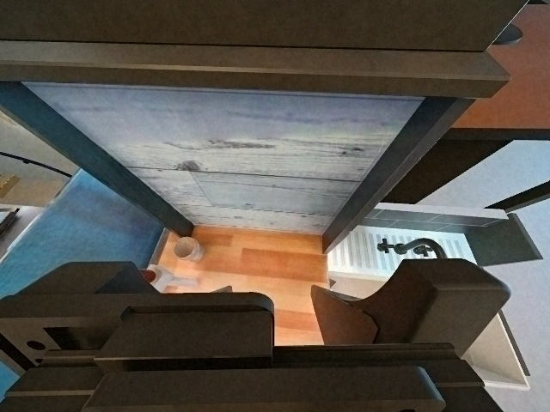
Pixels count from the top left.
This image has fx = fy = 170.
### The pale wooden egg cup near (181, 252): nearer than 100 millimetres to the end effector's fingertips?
No

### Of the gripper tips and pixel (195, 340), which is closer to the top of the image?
The gripper tips

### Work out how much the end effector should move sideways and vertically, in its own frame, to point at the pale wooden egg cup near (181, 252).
Left: 200 millimetres and down: 122 millimetres

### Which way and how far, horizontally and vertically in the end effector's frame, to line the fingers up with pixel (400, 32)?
Right: 72 millimetres and up: 176 millimetres

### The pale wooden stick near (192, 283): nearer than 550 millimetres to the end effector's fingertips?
Yes

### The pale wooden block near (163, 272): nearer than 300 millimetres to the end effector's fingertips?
Yes

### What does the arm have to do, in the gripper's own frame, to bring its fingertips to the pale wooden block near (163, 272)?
Left: 162 millimetres, down: 68 millimetres and forward: 88 millimetres

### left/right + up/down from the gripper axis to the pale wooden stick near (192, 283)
Left: 166 millimetres and down: 164 millimetres

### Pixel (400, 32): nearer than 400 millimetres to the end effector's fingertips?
Yes

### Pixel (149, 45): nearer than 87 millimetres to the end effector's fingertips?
No

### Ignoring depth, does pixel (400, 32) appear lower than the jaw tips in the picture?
No

